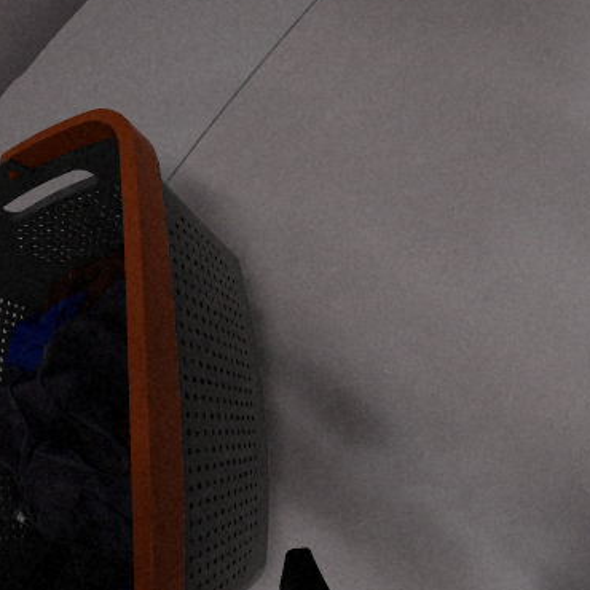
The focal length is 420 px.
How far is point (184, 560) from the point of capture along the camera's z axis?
16.5 centimetres

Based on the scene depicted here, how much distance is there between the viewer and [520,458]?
282mm

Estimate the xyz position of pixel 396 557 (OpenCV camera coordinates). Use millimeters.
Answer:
(88, 203, 285)

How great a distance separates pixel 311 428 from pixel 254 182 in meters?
0.242

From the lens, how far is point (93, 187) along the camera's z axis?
0.304 m

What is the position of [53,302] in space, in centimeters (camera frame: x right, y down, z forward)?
(-21.9, 0.8, 34.3)

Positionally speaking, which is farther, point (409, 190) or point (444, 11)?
point (444, 11)

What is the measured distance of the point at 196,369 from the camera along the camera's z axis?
0.239m

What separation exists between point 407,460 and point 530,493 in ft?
0.347

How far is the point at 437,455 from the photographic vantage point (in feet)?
0.990

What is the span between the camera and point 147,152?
0.227m

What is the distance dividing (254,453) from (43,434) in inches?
6.94

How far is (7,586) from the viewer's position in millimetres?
250

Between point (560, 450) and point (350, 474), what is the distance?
171 millimetres

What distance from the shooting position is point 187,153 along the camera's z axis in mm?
455

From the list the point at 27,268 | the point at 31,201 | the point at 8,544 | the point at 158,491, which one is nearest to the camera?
the point at 158,491

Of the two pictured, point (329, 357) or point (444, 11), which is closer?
point (329, 357)
